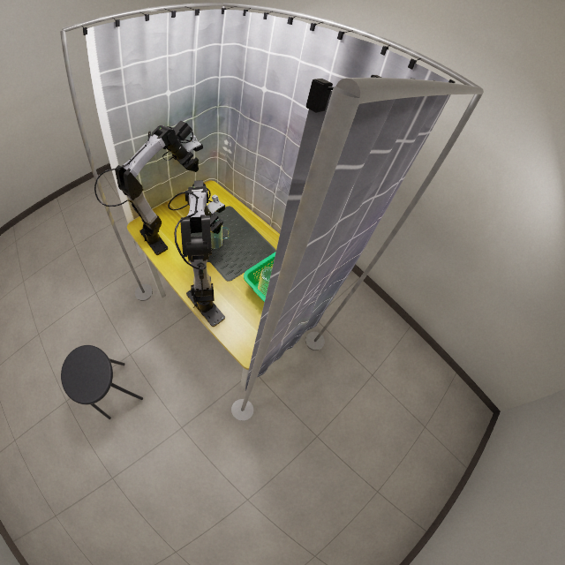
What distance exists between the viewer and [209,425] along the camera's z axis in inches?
60.29

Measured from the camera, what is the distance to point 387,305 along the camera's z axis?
7.322 feet

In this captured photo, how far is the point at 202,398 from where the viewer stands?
161.5cm

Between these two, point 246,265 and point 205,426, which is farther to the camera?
point 205,426

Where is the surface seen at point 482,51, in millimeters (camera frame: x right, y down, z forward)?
(942, -1088, 757)

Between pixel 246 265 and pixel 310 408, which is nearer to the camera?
pixel 246 265

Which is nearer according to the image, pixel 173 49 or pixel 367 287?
pixel 173 49

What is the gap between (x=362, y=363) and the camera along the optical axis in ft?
6.305

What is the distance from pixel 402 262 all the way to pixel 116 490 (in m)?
2.468

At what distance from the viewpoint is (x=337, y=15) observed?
1.118 m

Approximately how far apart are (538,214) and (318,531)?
220.2 centimetres

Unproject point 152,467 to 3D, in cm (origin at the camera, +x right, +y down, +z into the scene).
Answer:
(-78.7, 111.7, 131.4)

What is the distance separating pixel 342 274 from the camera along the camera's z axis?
3.386 feet

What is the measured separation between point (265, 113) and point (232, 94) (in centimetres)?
24.3

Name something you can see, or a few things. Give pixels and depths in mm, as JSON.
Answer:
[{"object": "stool", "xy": [87, 388], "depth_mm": 1094}]

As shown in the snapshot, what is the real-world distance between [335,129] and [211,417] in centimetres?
174.4

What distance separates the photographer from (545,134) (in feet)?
2.512

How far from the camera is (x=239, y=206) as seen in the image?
4.942 feet
